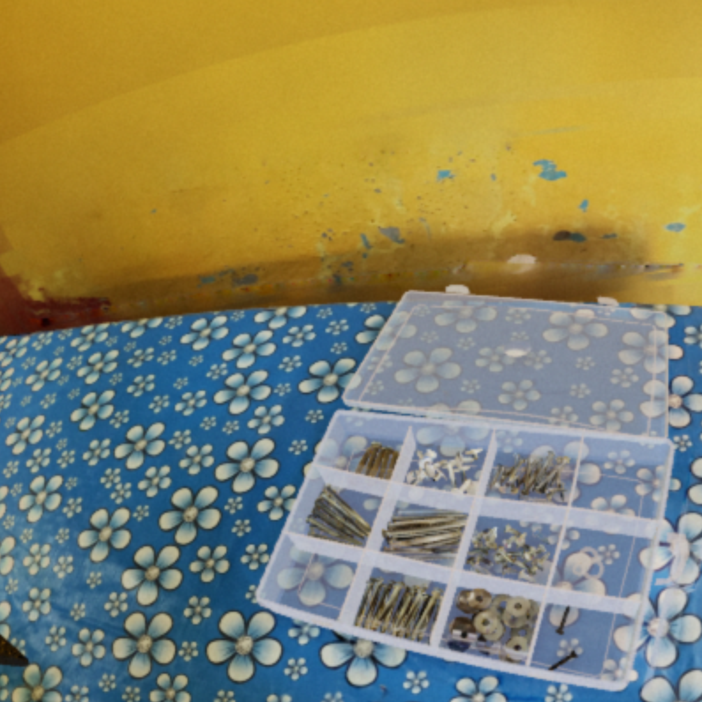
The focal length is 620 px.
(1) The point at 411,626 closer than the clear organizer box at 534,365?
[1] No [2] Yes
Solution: 2
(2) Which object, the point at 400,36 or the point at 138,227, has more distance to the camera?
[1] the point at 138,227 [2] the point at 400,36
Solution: 1
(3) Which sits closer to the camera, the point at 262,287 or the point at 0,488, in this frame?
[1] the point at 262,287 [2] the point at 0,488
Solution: 2
